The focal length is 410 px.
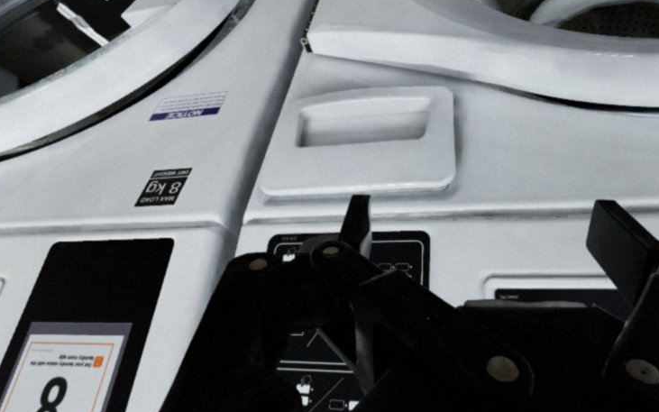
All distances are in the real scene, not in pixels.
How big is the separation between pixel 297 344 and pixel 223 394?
0.182 meters

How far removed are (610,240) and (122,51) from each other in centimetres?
43.5

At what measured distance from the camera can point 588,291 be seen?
202mm

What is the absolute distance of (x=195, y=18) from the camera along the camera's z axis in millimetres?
440

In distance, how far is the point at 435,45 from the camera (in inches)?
11.71

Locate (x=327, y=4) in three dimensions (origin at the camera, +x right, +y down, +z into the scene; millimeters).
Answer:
(4, -191, 381)

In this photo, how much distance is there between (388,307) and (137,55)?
420 millimetres

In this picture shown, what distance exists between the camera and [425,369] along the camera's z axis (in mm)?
81

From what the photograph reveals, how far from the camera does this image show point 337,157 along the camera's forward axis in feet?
0.943

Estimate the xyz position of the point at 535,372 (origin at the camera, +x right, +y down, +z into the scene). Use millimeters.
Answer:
(41, 32, 75)

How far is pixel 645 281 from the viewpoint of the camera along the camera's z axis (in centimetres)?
11.1

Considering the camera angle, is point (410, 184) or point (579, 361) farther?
point (410, 184)

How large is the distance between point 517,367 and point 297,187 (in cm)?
22.7

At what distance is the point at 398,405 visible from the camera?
7.4cm

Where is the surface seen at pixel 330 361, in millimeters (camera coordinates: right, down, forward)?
(5, 86, 243)

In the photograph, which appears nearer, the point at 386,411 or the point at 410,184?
the point at 386,411

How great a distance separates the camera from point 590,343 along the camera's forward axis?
8.0 centimetres

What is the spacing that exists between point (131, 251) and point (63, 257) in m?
0.058

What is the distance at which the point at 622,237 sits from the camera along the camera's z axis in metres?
0.121

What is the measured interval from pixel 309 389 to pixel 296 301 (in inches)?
5.83
